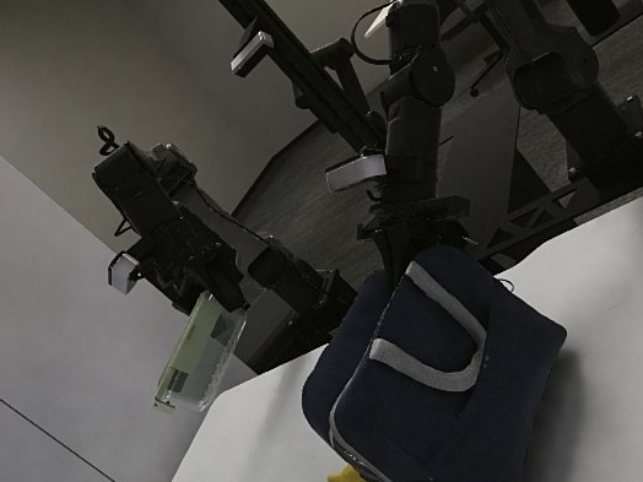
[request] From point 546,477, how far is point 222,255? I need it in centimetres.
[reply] 39.5 cm
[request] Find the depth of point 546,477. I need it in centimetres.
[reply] 51.6 cm
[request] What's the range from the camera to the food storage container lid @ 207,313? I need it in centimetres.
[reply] 62.5 cm
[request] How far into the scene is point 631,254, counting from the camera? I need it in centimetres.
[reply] 65.0 cm
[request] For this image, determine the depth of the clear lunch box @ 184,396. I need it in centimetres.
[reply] 60.1 cm
